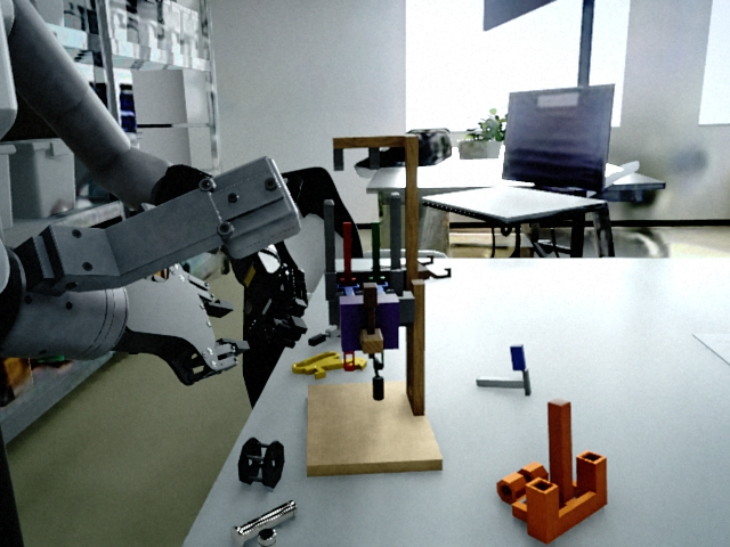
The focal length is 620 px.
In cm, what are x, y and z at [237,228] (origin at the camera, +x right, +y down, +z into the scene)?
(-6.7, -2.4, 32.4)

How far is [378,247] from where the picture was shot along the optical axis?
62.1cm

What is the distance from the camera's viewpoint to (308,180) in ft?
6.070

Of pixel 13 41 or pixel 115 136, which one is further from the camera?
pixel 115 136

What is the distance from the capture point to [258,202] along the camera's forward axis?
0.326 m

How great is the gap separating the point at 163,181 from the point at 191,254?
62.8 cm

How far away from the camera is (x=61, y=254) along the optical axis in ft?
0.959

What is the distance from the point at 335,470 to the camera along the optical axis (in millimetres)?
558

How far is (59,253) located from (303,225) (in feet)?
4.903

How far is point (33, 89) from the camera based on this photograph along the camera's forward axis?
2.715 feet

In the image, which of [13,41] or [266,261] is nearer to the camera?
[266,261]

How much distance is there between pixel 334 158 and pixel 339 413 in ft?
0.873

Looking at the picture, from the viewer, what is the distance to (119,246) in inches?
12.54

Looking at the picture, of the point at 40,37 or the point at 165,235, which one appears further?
the point at 40,37

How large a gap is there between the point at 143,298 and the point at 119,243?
80 millimetres

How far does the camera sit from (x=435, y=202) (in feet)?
4.829

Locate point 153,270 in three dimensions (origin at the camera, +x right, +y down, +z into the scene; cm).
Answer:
(-11.3, -0.2, 32.4)

